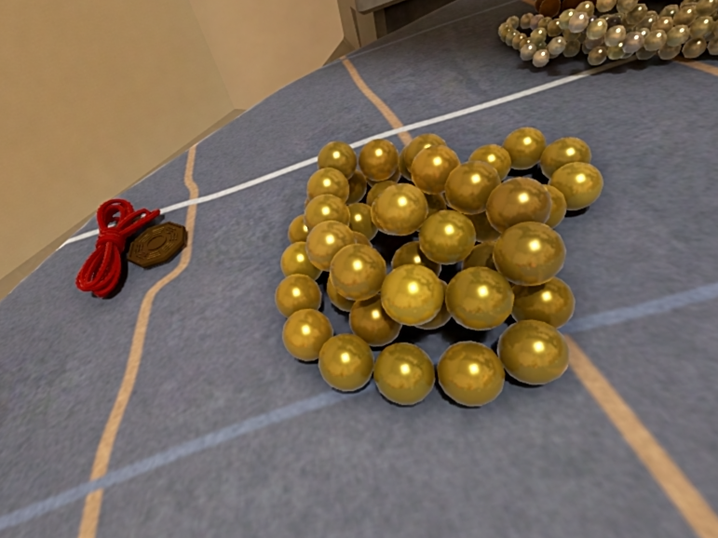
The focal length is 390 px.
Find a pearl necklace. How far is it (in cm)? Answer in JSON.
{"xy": [648, 35], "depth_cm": 12.3}
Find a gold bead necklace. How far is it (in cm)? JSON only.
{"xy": [416, 272], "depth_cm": 6.7}
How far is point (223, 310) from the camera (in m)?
0.11
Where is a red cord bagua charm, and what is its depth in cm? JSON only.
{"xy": [106, 244], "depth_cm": 13.4}
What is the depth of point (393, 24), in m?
0.44
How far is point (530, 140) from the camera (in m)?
0.10
